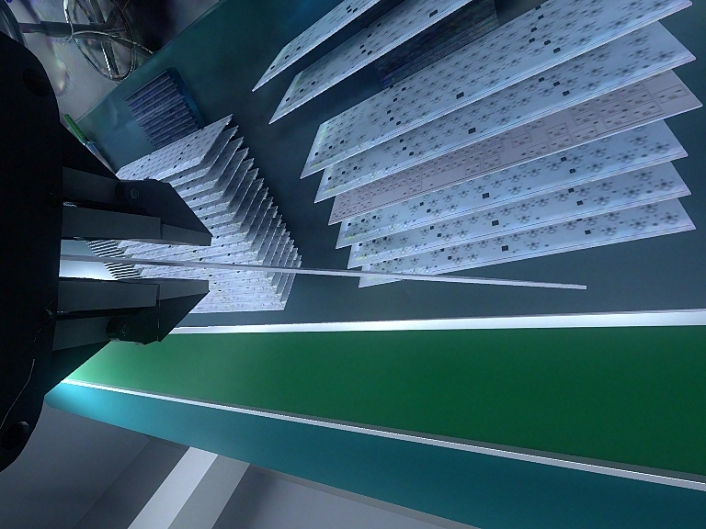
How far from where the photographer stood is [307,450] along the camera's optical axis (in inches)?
49.50

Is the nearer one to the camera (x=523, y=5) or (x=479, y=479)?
(x=523, y=5)

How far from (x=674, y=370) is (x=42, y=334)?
0.78 metres

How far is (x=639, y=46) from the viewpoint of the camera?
26.4 centimetres

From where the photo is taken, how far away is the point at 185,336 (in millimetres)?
1118

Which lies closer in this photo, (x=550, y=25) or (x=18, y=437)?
(x=18, y=437)

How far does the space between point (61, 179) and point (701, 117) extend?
1.784 ft

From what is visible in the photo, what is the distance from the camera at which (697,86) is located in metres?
0.33

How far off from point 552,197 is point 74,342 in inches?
16.16

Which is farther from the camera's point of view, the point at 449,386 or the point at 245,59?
the point at 449,386

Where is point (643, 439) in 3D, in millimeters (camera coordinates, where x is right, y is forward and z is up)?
(594, 621, -358)

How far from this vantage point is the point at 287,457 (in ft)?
4.56

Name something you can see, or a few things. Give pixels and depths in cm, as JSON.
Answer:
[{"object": "dark ribbed rack", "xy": [160, 103], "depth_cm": 56.5}, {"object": "thin white board", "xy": [408, 277], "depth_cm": 13.5}]

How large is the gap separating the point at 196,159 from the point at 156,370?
1.33m

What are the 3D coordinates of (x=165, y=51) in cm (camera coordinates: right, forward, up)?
(-32.1, 52.3, 36.6)

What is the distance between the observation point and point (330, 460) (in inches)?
48.37

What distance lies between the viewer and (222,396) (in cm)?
129.8

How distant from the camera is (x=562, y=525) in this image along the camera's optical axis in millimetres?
881
